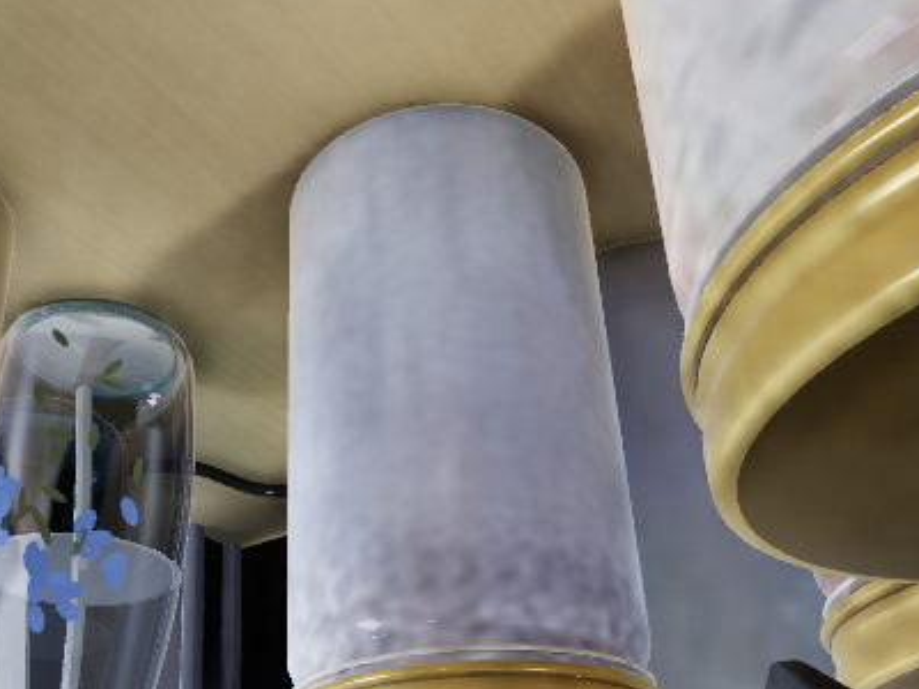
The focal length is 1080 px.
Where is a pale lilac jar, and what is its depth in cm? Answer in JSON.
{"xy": [394, 536], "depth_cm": 23.9}
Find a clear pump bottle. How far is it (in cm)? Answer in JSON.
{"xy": [40, 536], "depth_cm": 32.4}
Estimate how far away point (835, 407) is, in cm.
9.8
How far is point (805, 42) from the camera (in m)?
0.10
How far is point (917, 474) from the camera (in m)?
0.11
